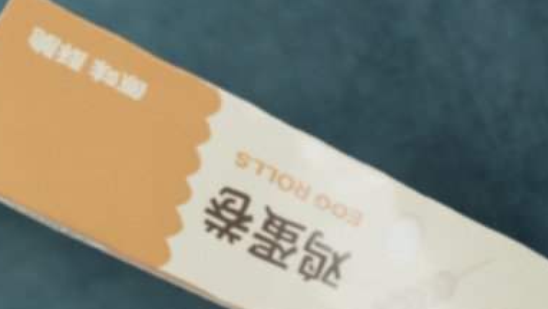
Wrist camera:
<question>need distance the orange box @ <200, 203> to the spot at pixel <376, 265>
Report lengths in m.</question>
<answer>0.053 meters</answer>
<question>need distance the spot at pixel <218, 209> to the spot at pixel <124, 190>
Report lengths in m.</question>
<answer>0.026 meters</answer>
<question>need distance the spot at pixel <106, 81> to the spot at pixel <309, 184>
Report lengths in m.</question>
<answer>0.062 meters</answer>
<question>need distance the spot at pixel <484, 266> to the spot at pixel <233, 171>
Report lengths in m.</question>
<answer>0.080 meters</answer>
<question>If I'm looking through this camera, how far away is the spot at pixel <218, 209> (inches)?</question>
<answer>8.6 inches</answer>
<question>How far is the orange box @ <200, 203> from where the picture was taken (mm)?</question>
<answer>218 millimeters</answer>
